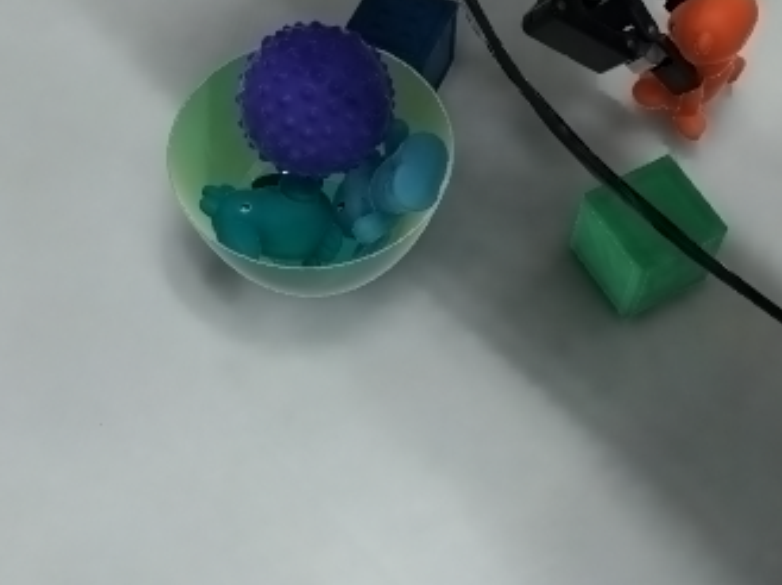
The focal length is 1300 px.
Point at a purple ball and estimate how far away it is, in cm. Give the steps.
Pixel: (341, 91)
Endpoints: (314, 21), (314, 180)
Size in pixels = 180 - 21 = 159 px
Real size ≈ 8.3 cm
Depth = focal length * real size / size in pixels = 1300 * 8.3 / 159 = 67.9 cm
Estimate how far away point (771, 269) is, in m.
0.716
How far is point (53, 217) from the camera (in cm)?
77.8
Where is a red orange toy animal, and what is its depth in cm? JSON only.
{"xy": [697, 24], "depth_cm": 69.1}
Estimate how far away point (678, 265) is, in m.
0.681
